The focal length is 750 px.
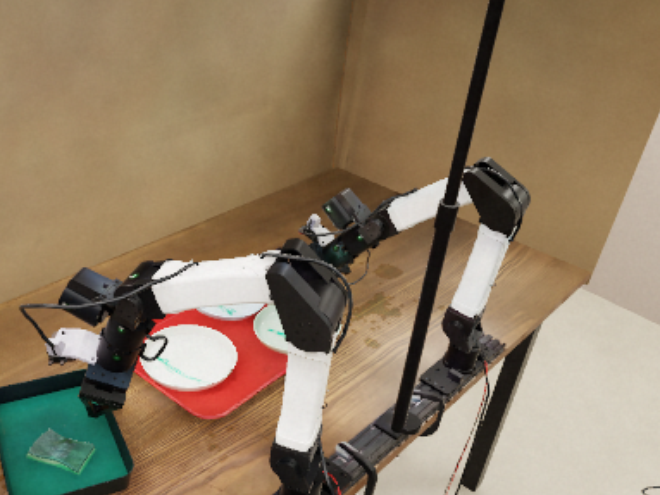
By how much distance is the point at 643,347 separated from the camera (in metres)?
3.006

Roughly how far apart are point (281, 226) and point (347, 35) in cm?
56.5

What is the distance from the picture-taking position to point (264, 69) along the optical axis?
1.862m

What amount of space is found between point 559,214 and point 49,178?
1256 millimetres

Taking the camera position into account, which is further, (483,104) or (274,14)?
(483,104)

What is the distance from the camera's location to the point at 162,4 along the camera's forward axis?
1.539 meters

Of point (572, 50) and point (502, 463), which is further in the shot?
point (502, 463)

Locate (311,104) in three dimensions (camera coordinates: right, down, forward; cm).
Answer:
(-5.2, -39.1, 207.1)

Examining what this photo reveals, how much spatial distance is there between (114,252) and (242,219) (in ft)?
1.185

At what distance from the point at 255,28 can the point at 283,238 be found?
0.509 metres

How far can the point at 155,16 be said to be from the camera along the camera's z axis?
1.538 m

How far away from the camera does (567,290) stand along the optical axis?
6.168 ft

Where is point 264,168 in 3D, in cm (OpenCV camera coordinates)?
(-17.6, -21.3, 202.7)

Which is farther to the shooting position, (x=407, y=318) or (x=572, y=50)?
(x=572, y=50)

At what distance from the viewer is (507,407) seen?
2.063 m

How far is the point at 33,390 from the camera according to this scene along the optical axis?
130.0cm

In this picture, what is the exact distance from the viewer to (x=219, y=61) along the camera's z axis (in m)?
1.730
